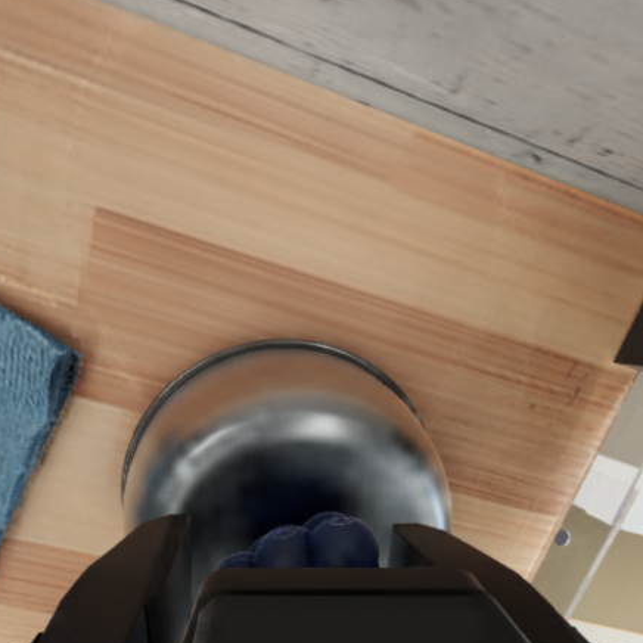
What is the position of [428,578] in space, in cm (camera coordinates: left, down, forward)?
(-1.0, 2.4, 3.7)

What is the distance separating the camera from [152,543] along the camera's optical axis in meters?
0.078

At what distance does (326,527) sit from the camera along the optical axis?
0.085 metres

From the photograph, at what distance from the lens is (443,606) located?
3.4 centimetres

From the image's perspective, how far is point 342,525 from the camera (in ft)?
0.277

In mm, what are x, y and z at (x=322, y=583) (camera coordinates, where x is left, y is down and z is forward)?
(0, 24, 35)

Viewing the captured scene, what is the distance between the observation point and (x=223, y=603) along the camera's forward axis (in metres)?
0.032

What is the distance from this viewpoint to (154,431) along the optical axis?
12.4cm

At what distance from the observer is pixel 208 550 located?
0.343 feet

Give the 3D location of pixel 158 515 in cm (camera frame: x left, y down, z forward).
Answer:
(4.4, 5.3, 10.4)

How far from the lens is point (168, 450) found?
0.111 meters

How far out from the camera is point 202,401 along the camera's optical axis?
4.72 inches
